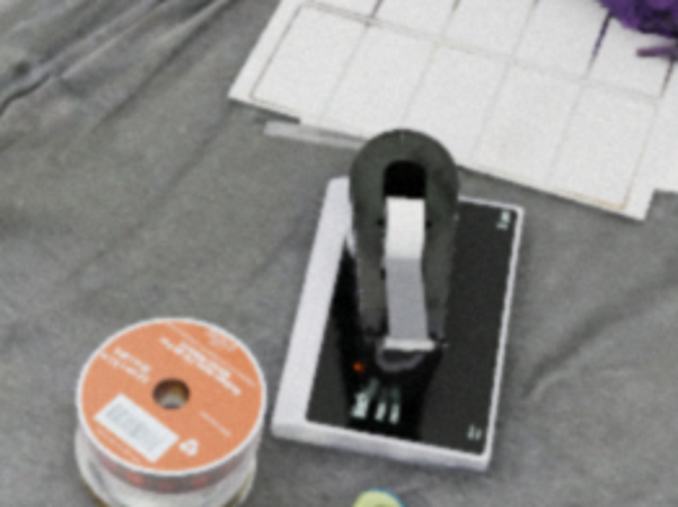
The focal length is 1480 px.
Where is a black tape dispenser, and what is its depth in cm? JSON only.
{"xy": [402, 311], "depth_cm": 79.6}
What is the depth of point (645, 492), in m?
0.822
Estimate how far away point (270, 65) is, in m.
1.005
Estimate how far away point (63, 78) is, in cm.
99.0
